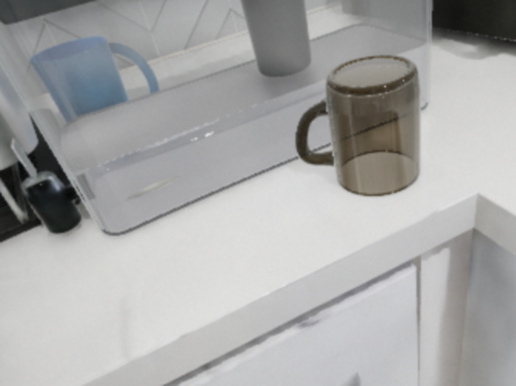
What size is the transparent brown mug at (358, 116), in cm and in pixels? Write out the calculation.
Actual size ≈ 10.7 cm
Endpoints: (358, 58), (358, 194)
Apparent size = 194 − 58 = 136 px
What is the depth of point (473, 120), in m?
0.416
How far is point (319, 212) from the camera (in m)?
0.346
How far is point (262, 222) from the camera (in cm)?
34.8
